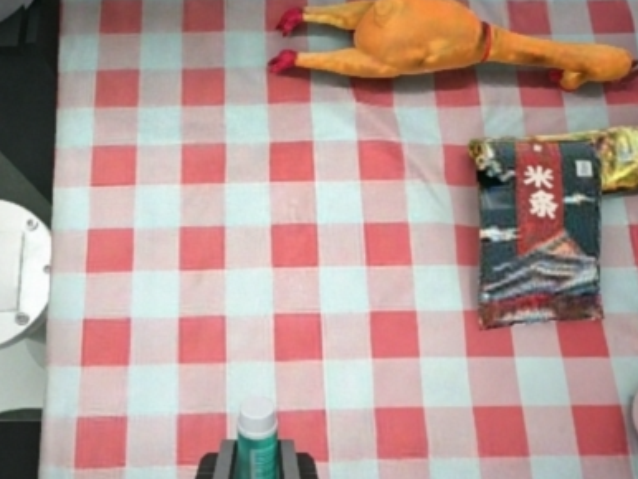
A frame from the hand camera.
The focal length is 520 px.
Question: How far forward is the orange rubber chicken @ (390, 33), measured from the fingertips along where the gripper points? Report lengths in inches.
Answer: Roughly 12.0 inches ahead of the tips.

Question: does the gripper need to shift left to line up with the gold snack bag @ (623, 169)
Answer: no

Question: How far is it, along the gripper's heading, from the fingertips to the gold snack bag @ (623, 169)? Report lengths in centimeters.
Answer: 28.8 centimeters from the fingertips.

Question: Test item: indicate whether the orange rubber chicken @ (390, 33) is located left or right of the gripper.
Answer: Going by the photo, right.

